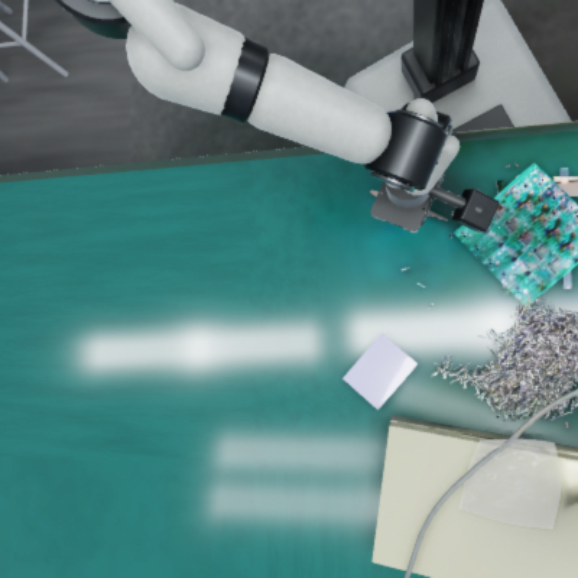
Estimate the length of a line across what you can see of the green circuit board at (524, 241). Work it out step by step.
Actual size ≈ 14.9 cm
Edges: (492, 273), (570, 197)
Size in the image = √((570 − 492)² + (273 − 197)²) = 109 px
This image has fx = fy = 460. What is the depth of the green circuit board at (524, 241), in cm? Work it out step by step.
Distance = focal length × actual size / size in the image = 460 × 14.9 / 109 = 62.9 cm
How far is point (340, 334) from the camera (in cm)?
71.7
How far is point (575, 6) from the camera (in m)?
1.365
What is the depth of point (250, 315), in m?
0.749
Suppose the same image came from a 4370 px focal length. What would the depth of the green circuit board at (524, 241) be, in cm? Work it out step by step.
Distance = focal length × actual size / size in the image = 4370 × 14.9 / 109 = 597.4 cm
